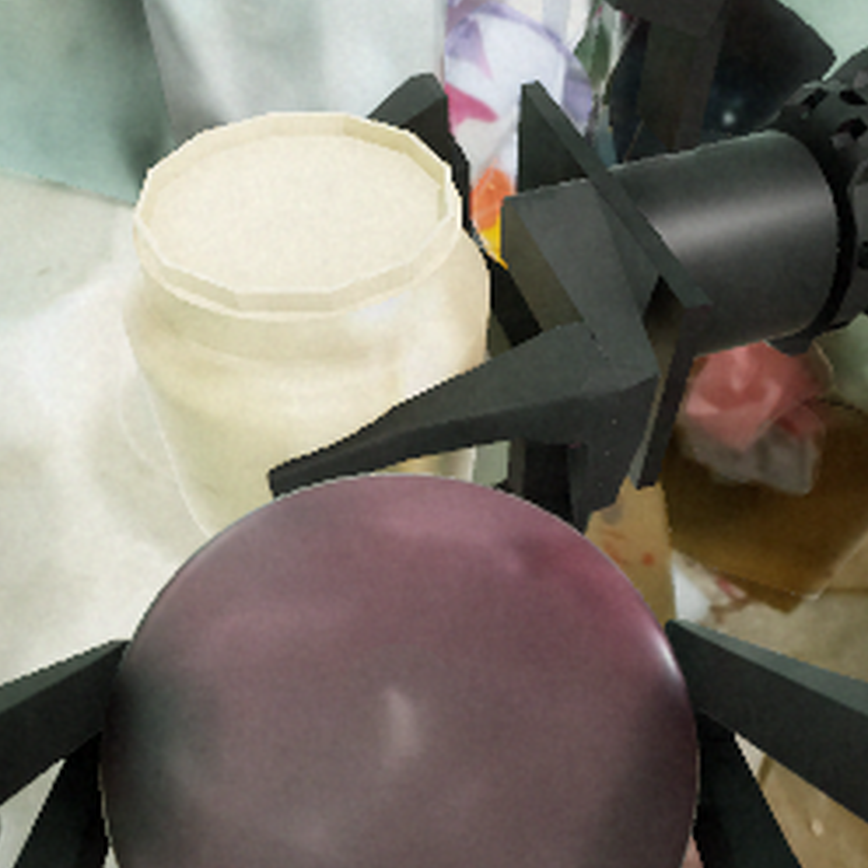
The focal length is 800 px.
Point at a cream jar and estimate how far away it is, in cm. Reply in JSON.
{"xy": [337, 253], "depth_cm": 17.7}
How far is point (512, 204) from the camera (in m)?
0.20
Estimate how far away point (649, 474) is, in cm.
21.9
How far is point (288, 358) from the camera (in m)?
0.17
